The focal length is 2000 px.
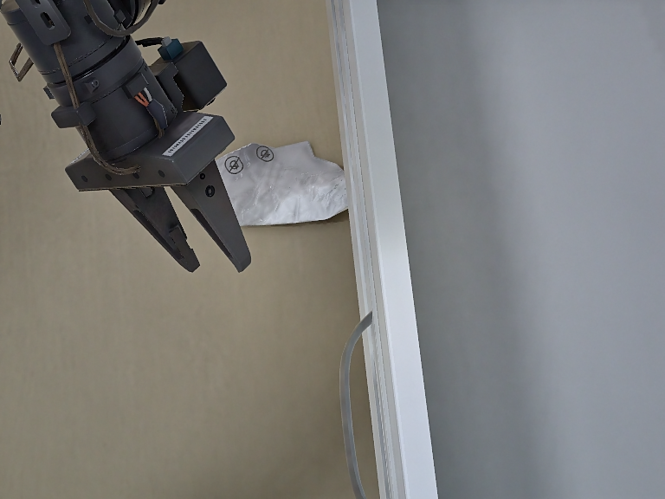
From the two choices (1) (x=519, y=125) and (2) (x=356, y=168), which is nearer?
(2) (x=356, y=168)

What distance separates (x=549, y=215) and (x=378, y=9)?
7.84 inches

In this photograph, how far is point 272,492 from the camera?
1.551 m

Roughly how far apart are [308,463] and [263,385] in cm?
7.6

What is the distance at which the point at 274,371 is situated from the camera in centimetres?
159.9

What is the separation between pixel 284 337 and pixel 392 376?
0.498 meters

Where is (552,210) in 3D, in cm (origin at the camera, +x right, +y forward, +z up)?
(14.7, 134.4, 2.6)

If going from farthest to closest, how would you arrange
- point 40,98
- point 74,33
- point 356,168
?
point 40,98 → point 356,168 → point 74,33

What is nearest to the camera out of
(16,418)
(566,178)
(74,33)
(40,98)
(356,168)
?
(74,33)

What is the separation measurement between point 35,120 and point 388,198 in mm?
606

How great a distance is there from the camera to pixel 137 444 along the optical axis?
1567mm

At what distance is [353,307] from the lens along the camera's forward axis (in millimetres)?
1627

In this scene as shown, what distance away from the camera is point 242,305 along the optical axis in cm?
162.5

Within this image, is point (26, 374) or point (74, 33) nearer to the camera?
point (74, 33)

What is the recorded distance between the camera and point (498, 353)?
1.294m

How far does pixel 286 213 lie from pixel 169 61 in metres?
0.431

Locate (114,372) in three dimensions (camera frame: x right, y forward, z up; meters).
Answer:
(-0.173, 1.594, -0.098)

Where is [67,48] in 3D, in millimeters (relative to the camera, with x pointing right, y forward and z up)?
(-155, 1165, 117)

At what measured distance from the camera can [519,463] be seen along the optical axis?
1.260 metres

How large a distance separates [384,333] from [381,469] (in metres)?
0.127

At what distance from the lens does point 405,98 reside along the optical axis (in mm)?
1382

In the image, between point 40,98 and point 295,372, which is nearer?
point 295,372

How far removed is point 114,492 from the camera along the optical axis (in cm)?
154.8
